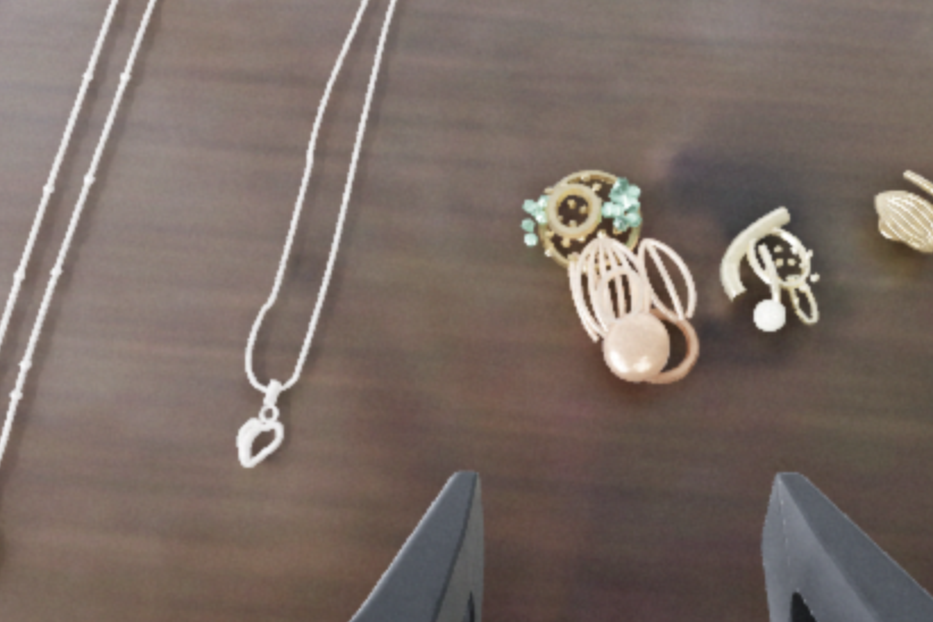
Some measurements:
- range to the rose gold wire earring seen at [641, 293] from gripper tips: 4.0in
- left or right from the gripper to the earring seen at [539, 209]: left
- the gold jewelry seen at [775, 309] horizontal side vs hand: right
